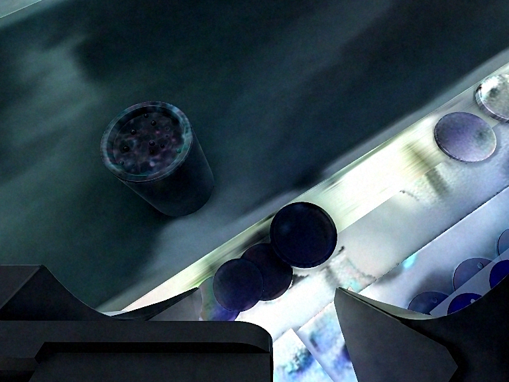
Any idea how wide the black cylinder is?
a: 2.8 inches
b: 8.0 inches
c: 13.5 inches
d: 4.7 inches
a

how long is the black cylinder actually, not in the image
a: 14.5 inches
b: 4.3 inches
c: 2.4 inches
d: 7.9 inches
b

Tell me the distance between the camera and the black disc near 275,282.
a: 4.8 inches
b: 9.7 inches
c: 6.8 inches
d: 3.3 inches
b

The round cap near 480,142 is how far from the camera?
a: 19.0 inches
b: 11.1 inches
b

